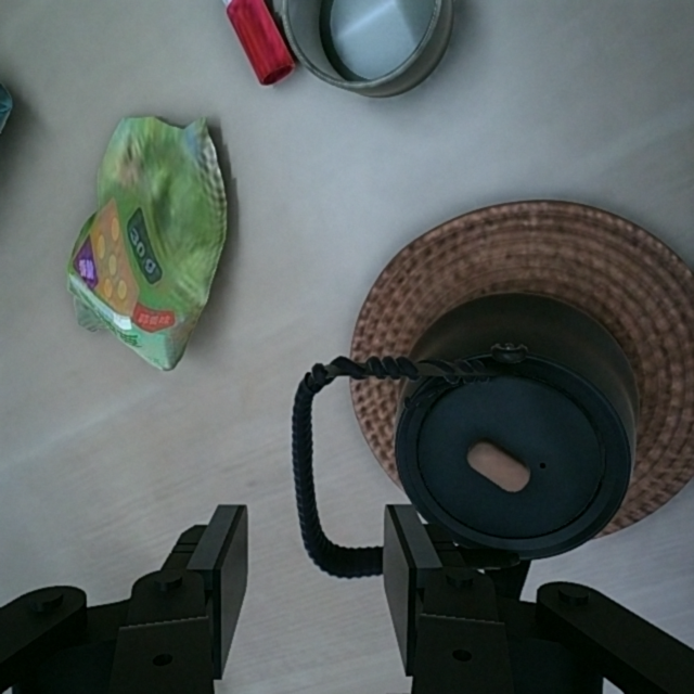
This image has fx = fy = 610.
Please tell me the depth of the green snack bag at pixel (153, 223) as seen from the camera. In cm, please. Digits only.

27.8

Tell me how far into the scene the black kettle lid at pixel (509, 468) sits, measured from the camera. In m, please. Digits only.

0.204

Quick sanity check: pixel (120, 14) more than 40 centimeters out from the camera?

Nope.

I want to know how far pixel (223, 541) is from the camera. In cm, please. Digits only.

12.7

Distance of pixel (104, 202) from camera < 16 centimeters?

Nope.

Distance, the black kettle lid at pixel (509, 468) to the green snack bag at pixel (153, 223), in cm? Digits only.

18.7

